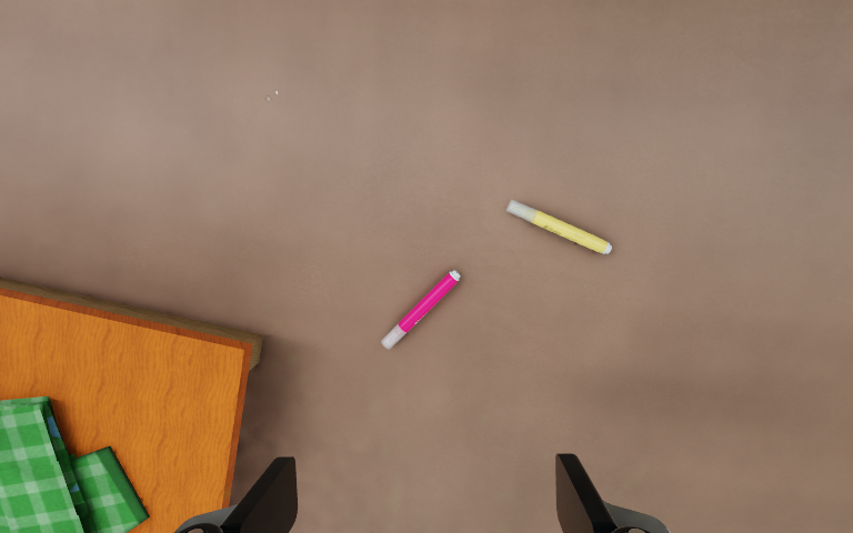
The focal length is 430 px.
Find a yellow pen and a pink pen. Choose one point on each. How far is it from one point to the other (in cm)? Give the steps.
Yellow pen: pixel (595, 242), depth ≈ 52.2 cm
Pink pen: pixel (439, 288), depth ≈ 54.4 cm
Offset across the image ≈ 19.5 cm
Depth offset = 54.4 − 52.2 = 2.2 cm
Straight-line distance = √(offset across the image² + depth offset²) = √(19.5² + 2.2²) = 19.6 cm
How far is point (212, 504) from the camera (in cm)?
51.7
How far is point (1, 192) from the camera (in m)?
0.576
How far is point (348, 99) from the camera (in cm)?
52.8
